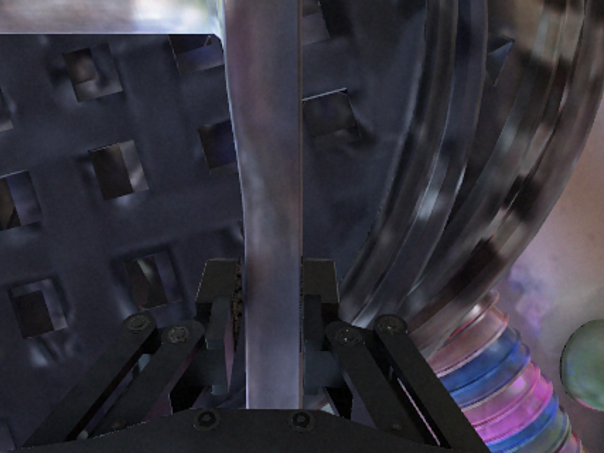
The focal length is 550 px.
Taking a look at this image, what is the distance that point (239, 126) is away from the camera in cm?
13.8

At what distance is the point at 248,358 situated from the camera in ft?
0.481

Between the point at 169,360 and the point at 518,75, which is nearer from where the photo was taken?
the point at 169,360

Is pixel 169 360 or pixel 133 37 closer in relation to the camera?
pixel 169 360

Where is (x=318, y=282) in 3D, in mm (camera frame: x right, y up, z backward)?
(4, -13, -132)

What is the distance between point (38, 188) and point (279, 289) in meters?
0.112

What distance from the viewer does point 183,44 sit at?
0.706 ft

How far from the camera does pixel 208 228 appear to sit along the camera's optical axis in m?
0.202

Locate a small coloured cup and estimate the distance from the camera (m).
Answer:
(545, 394), 0.285 m

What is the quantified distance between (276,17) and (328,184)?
0.081 metres

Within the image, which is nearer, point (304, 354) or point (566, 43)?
point (304, 354)

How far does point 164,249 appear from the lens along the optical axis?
20.3cm

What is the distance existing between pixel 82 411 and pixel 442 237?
0.498 ft

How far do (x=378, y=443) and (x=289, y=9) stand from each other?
0.313ft

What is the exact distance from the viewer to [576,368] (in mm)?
336

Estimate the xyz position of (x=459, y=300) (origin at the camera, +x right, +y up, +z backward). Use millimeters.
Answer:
(63, -30, -220)

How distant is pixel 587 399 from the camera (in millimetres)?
337

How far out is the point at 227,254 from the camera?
0.664 feet
